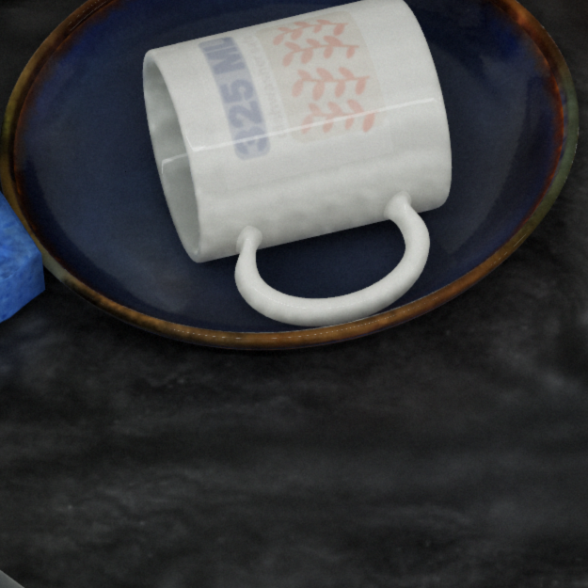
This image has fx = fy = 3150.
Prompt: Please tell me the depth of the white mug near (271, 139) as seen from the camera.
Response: 44.2 in

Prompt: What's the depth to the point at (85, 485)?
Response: 43.9 in

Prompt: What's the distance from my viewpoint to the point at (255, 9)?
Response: 49.9 in

